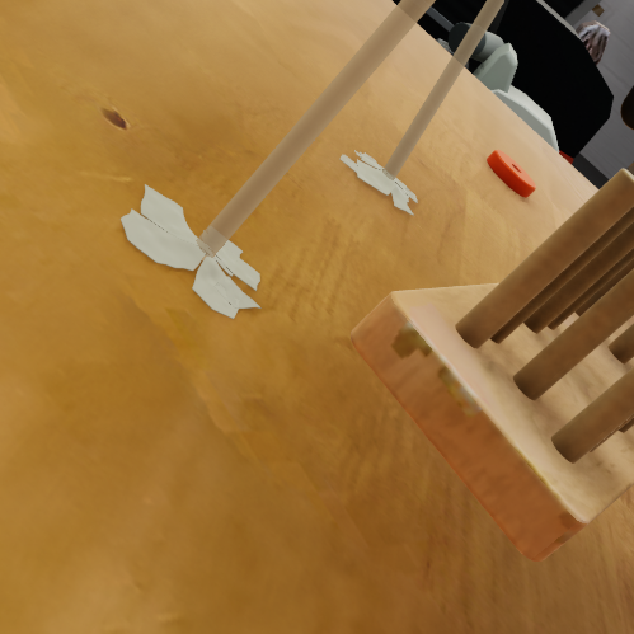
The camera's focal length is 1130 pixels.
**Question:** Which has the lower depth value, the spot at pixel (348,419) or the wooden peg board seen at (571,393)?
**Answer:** The closer one is the wooden peg board seen at (571,393).

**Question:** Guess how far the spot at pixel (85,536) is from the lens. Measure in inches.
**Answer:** Somewhere near 8.2 inches.

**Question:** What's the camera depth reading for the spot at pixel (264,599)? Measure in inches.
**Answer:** It's roughly 9.2 inches from the lens.

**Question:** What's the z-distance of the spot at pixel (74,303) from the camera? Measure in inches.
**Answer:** It's about 10.4 inches away.

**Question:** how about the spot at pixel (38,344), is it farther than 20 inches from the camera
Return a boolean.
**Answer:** False

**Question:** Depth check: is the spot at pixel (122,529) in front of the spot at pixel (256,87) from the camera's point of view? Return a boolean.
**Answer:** True

